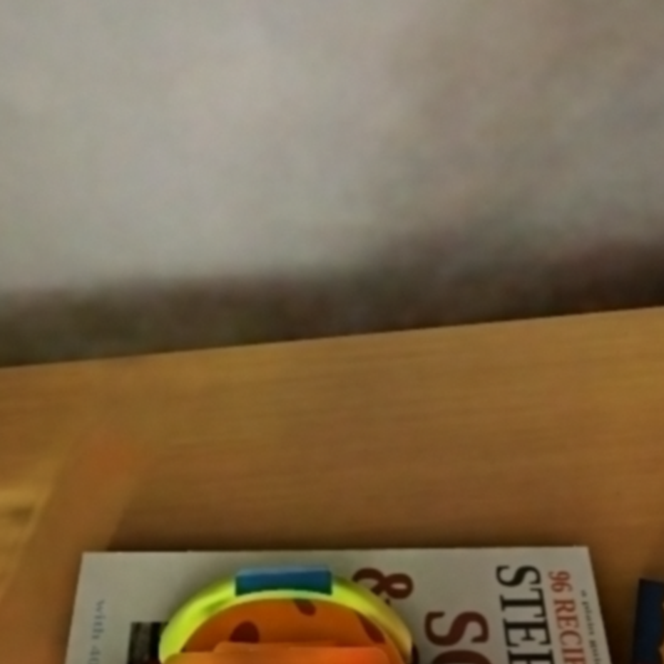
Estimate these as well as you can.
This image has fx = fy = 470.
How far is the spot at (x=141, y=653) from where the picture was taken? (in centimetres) About 13.7 centimetres from the camera.
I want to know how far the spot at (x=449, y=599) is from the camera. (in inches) Close to 6.0 inches.
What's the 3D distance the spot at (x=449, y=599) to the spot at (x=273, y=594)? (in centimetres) The distance is about 6.6 centimetres.
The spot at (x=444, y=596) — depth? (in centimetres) Close to 15.2 centimetres.
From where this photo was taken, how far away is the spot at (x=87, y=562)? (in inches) It's 5.8 inches away.
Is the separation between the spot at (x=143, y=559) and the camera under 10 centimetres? no
